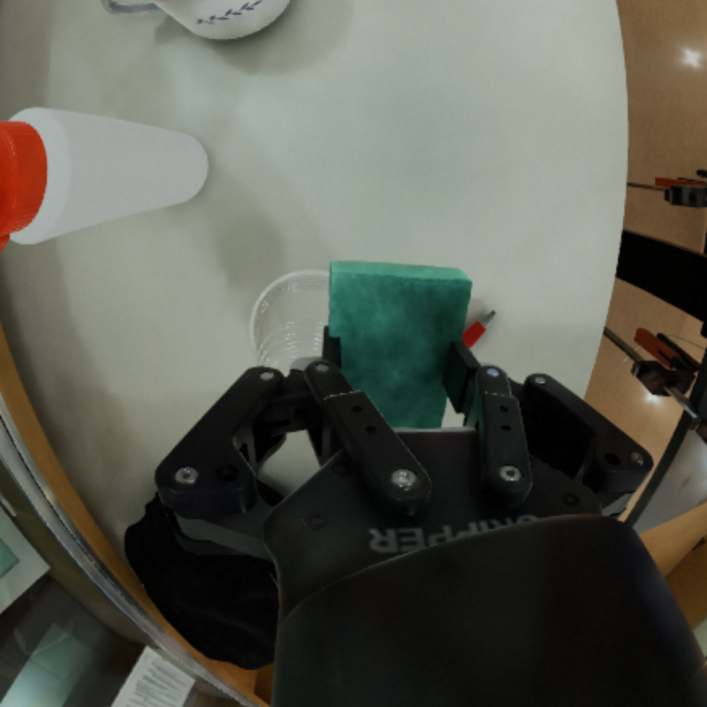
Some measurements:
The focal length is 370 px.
Query: Which is nearer to the camera, would you say: pixel (x=241, y=643) or the white bottle @ (x=81, y=191)? Format: JSON
Result: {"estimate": "white bottle @ (x=81, y=191)"}
Query: Is distance camera to pixel (x=502, y=424) smaller than 2.5 in? Format: JSON
Result: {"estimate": false}
Query: Is pixel (x=138, y=44) or is the orange cap @ (x=4, y=173) the farther one from the camera? Format: JSON
Result: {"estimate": "pixel (x=138, y=44)"}
Query: What's the camera depth reading for pixel (x=677, y=392) in inches? Roughly is fine. Format: JSON
Result: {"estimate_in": 11}
Query: distance camera pixel (x=596, y=215)
Answer in inches. Roughly is fine. Format: JSON
Result: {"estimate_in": 9}
Query: Can you tell how far pixel (x=395, y=139) is from the camera in inches? Roughly is fine. Format: JSON
Result: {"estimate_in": 9}
Query: From this vantage point, how far off is pixel (x=60, y=503) in inches? Roughly is fine. Format: JSON
Result: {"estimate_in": 10}
